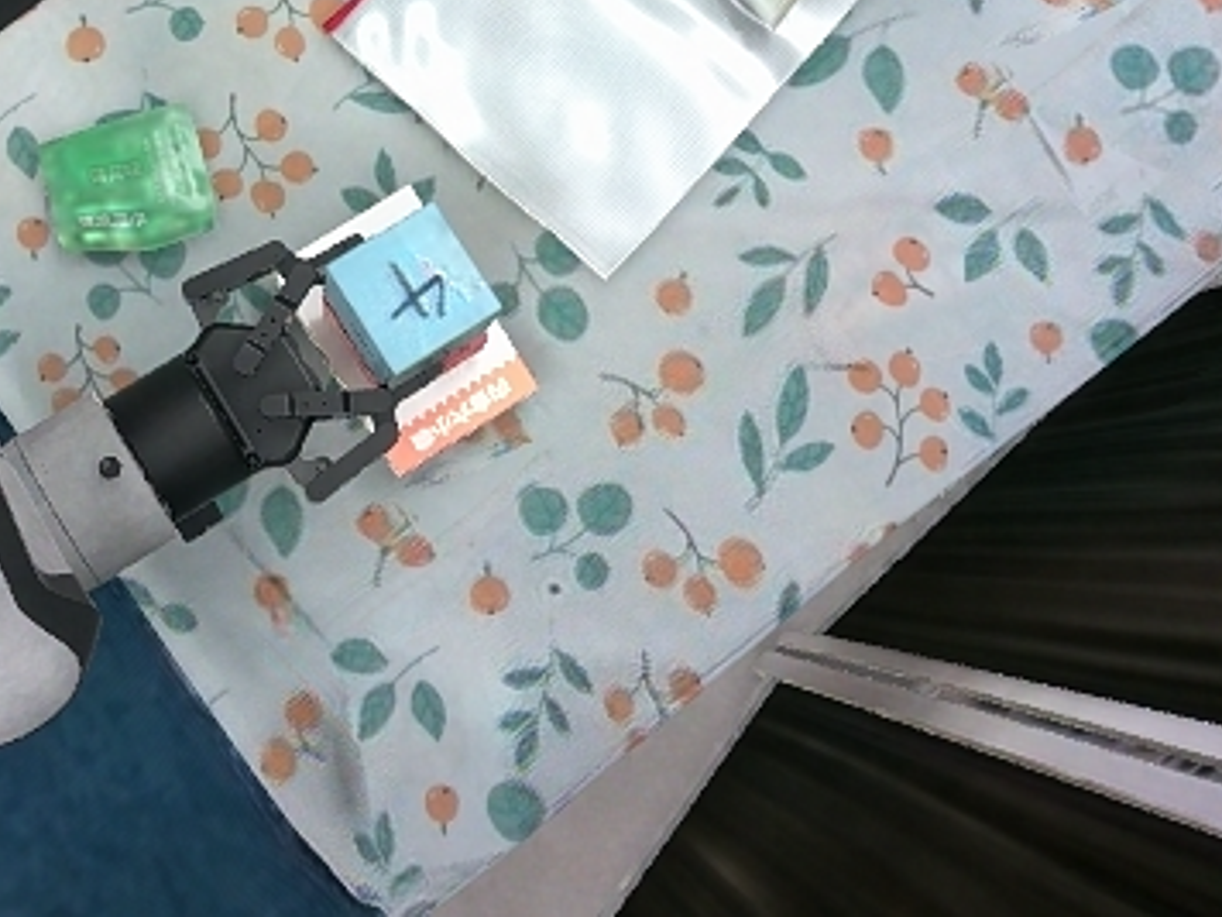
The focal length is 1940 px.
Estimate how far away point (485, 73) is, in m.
1.233
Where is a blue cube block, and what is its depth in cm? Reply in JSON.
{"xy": [399, 279], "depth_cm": 101.6}
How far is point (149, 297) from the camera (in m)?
1.203
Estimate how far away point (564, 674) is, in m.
1.179
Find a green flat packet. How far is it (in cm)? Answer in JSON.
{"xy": [111, 166], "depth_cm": 120.5}
